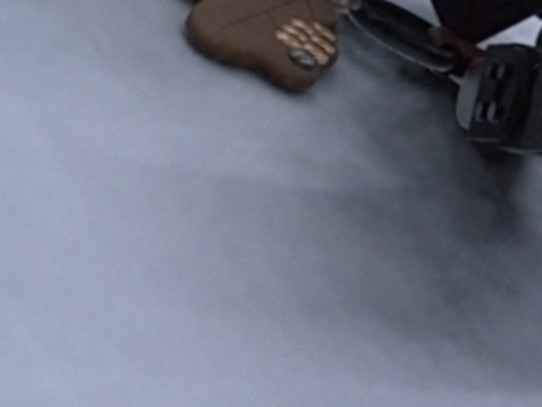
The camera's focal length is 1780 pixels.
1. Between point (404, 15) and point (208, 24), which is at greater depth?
point (404, 15)
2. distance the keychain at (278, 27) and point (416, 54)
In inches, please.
1.5
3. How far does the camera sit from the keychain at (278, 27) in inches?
14.7
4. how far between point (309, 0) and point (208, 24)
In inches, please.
1.8
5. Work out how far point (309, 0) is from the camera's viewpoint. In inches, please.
15.5
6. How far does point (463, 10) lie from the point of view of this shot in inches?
16.6
